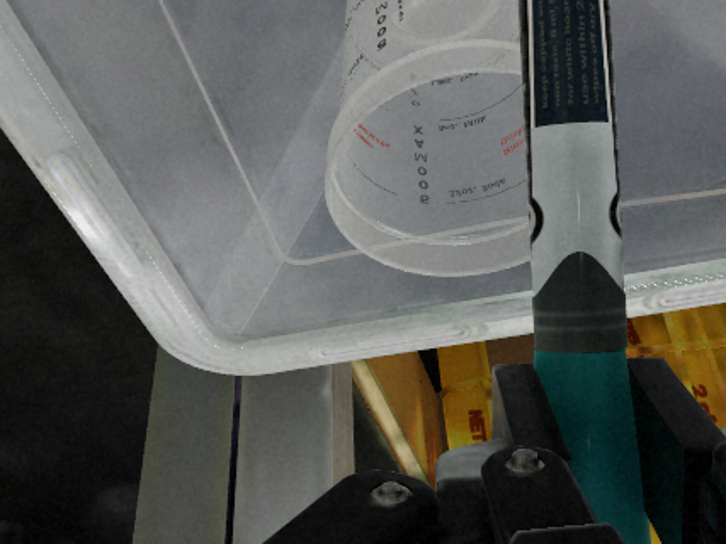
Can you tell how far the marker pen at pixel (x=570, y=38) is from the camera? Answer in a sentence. The marker pen at pixel (x=570, y=38) sits about 6.1 in away.
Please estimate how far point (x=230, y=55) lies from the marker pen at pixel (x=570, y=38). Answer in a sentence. It's about 10.0 in.
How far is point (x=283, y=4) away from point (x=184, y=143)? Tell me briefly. Best guess: 3.4 in.
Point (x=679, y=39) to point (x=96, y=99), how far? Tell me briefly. approx 9.8 in
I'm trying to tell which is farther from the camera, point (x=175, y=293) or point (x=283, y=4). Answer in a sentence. Point (x=175, y=293), it's more distant.
